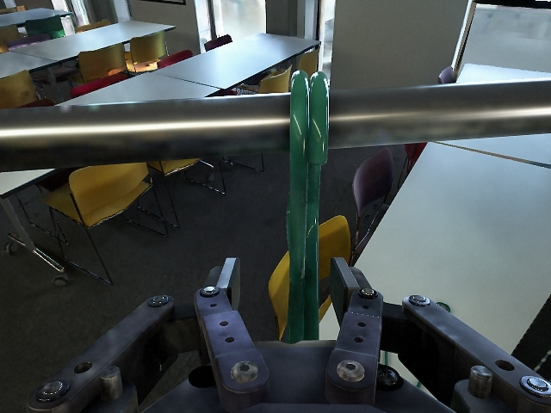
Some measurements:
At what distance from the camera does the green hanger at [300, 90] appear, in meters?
roughly 0.145 meters
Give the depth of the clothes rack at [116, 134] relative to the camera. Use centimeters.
roughly 14.6 centimeters
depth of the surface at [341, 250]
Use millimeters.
roughly 1499 millimeters
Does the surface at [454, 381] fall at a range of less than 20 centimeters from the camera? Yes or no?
yes
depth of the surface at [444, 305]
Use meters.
roughly 1.113 meters
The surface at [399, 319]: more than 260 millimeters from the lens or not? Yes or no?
no
